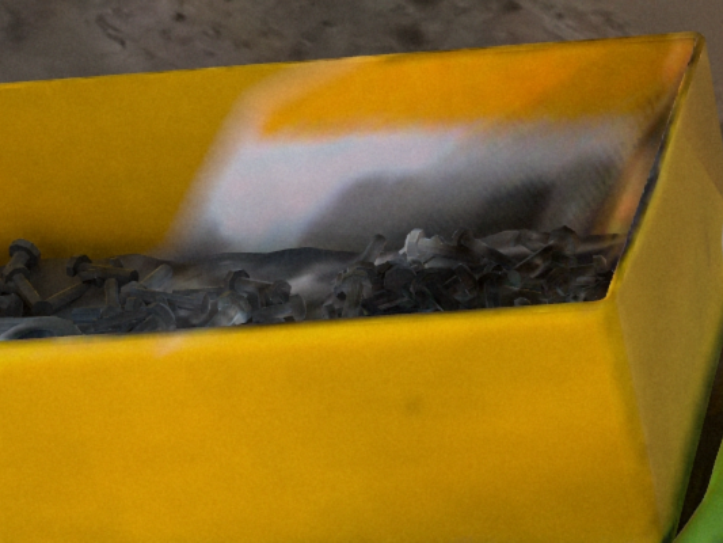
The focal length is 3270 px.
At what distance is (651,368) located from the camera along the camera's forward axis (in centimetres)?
54.3

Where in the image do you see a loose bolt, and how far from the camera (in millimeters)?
(357, 283), 605 millimeters

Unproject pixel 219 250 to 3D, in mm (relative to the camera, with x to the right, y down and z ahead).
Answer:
(-28, -4, 644)

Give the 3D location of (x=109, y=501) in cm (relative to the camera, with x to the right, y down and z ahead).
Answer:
(-4.4, 4.0, 57.1)

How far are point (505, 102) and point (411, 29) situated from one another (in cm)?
11.7

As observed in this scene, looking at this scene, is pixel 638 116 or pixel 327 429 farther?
pixel 638 116

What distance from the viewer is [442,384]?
538 millimetres

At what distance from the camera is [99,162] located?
0.639m

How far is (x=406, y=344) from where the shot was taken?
535 mm

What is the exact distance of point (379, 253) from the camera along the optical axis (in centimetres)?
62.1

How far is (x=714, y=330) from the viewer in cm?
58.9

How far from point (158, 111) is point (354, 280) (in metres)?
0.055

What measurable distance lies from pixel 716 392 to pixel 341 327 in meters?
0.084

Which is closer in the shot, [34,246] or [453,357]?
[453,357]

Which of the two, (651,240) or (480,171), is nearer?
(651,240)

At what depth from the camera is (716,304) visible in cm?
59.2

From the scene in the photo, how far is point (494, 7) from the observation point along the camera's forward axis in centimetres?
72.0

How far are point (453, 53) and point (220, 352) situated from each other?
89mm
